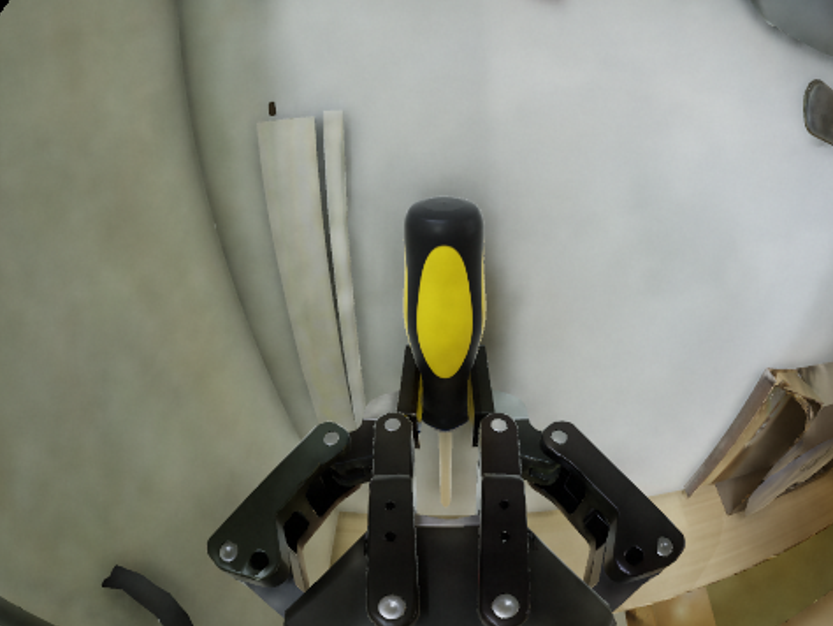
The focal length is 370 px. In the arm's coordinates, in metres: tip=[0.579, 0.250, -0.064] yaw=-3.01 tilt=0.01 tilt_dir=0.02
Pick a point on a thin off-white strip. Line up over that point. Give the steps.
Thin off-white strip: at (336, 136)
Spot straight below the gripper: (445, 347)
Gap right in the picture ≈ -0.035 m
Gap up in the picture ≈ 0.091 m
Picture right, in the arm's axes = (cos(yaw), sin(yaw)) = (cos(-3.01), sin(-3.01)) = (-0.991, -0.131)
Picture up, in the arm's axes = (-sin(yaw), cos(yaw)) = (0.131, -0.991)
Move = gap right × picture right + gap up × picture up = -0.035 × (-0.991, -0.131) + 0.091 × (0.131, -0.991) = (0.047, -0.086) m
Target = tip + move = (0.579, 0.250) + (0.047, -0.086) = (0.626, 0.164) m
Distance to move = √(0.047² + (-0.086)²) = 0.098 m
Lined up to begin with (within 0.02 m)? 0.098 ≥ 0.02, so no
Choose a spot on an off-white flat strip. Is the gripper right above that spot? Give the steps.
Off-white flat strip: at (310, 252)
Spot straight below the gripper: (445, 347)
Gap right in the picture ≈ -0.050 m
Gap up in the picture ≈ 0.049 m
Picture right, in the arm's axes = (cos(yaw), sin(yaw)) = (cos(-3.01), sin(-3.01)) = (-0.991, -0.131)
Picture up, in the arm's axes = (-sin(yaw), cos(yaw)) = (0.131, -0.991)
Move = gap right × picture right + gap up × picture up = -0.050 × (-0.991, -0.131) + 0.049 × (0.131, -0.991) = (0.056, -0.042) m
Target = tip + move = (0.579, 0.250) + (0.056, -0.042) = (0.635, 0.208) m
Distance to move = √(0.056² + (-0.042)²) = 0.070 m
Lined up (within 0.02 m)? 0.070 ≥ 0.02, so no
